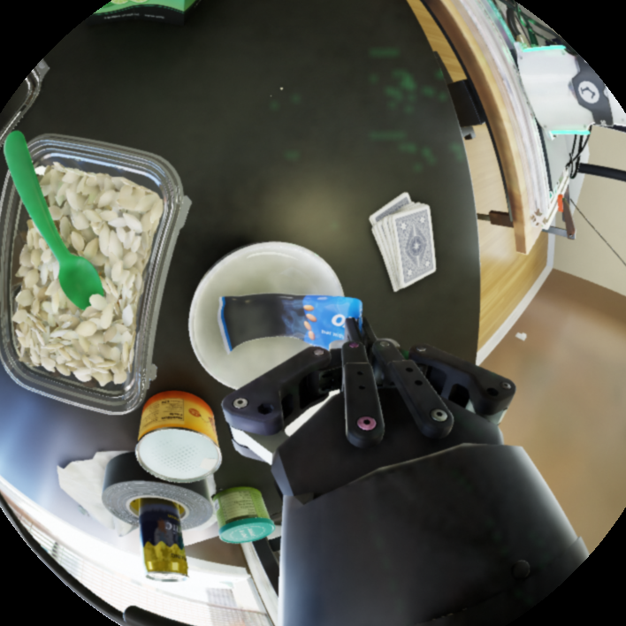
measured depth of the green spoon at (73,279)	4.9 in
the tin at (168,450) observed depth	7.3 in
the surface at (515,114) depth	8.6 in
farther one between the snack wrapper at (320,312) and the surface at (190,400)	the surface at (190,400)
camera depth of the surface at (141,540)	6.4 in
the surface at (309,263) depth (from camera)	7.6 in
true distance the snack wrapper at (320,312) to the green spoon at (73,279)	7.4 in
how much farther the surface at (221,361) is than the surface at (275,438)	4.3 in
